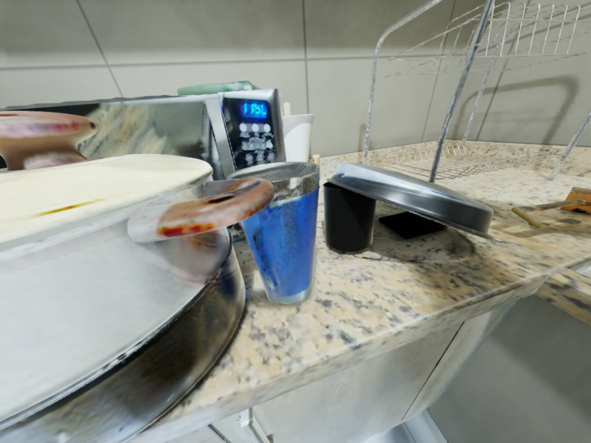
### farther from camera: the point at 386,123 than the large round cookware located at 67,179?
Yep.

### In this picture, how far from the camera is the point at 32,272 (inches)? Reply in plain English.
It's about 3.0 in away.

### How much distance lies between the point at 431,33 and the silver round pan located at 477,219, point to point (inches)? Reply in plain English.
Estimated: 34.5 in.

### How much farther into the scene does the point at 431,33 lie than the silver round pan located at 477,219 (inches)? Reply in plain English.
I'd say 17.5 in.

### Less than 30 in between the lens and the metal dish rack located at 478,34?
Yep.

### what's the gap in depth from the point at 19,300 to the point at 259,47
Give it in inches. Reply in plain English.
18.4 in farther.

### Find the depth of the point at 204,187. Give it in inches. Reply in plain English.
The depth is 6.1 in.

